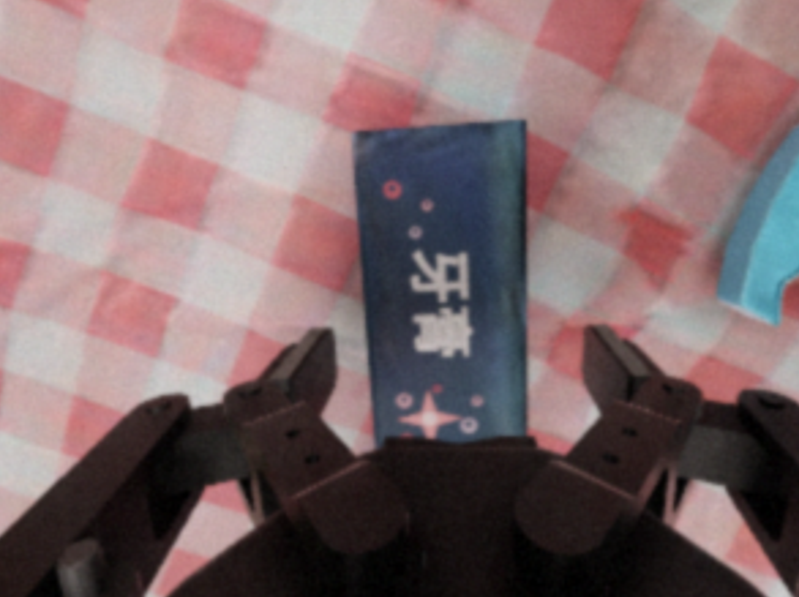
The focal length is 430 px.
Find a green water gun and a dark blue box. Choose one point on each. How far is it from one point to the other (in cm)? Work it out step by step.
Green water gun: at (748, 282), depth ≈ 14.4 cm
Dark blue box: at (424, 347), depth ≈ 13.7 cm
Gap in the image plane ≈ 11.1 cm
Depth gap = 14.4 − 13.7 = 0.7 cm
Distance = √(gap in the image plane² + depth gap²) = √(11.1² + 0.7²) = 11.1 cm
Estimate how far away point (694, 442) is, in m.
0.096
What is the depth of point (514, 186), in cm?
12.6
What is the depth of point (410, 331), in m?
0.136
